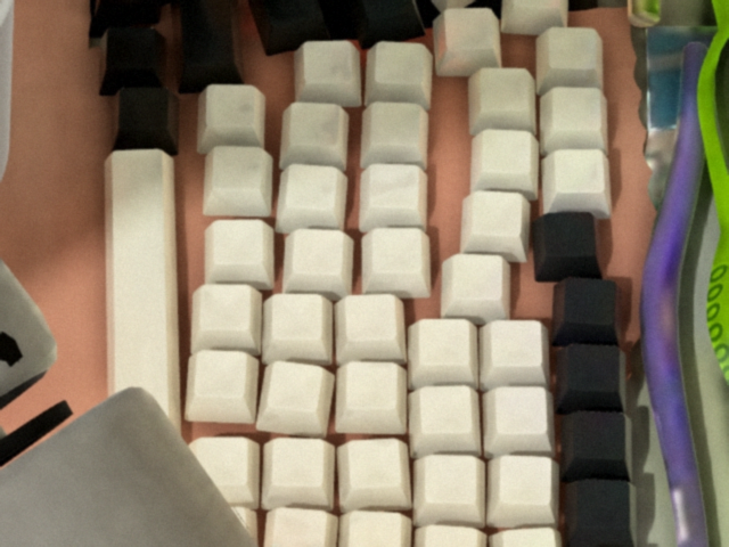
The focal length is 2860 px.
* **the purple toothbrush at (660, 258) distance from lens (millimeters):** 723
* **the white spare keycap at (303, 410) depth estimate (millimeters):** 702
* **point (440, 376) distance to camera (millimeters):** 711
* **the long white keycap at (152, 237) distance from viewpoint (millimeters):** 722
* **measured depth of point (132, 23) (millimeters):** 762
